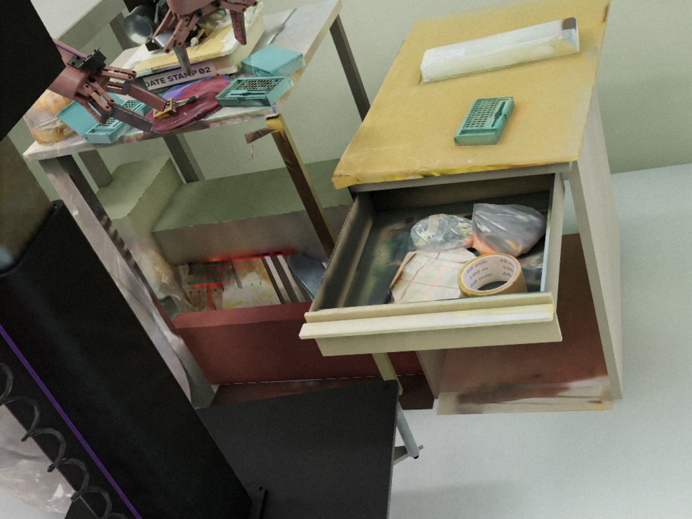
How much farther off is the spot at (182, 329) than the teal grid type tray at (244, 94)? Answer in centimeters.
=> 55 cm
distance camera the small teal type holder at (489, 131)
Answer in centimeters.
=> 132 cm
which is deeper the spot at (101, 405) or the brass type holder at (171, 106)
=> the brass type holder at (171, 106)
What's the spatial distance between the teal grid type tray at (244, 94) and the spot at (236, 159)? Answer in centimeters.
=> 109 cm
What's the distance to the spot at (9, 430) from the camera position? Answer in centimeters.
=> 157 cm
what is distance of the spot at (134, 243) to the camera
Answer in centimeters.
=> 186 cm
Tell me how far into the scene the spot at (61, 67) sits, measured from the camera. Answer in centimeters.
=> 85 cm
